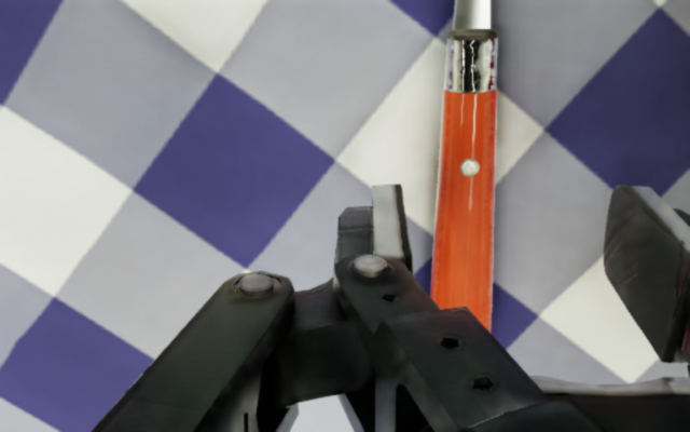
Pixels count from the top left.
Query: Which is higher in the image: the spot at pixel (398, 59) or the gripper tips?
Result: the spot at pixel (398, 59)
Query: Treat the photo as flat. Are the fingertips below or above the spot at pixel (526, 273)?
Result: above
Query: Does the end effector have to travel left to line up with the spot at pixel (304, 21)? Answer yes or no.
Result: yes
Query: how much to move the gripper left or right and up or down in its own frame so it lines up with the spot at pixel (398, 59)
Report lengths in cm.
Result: 2.1 centimeters to the left; 2.7 centimeters up
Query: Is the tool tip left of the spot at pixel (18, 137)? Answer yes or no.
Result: no
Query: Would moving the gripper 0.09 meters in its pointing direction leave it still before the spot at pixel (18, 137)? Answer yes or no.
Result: no
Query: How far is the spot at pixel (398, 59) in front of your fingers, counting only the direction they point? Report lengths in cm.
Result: 4.2 centimeters
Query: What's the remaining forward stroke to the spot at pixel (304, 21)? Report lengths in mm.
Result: 42 millimeters
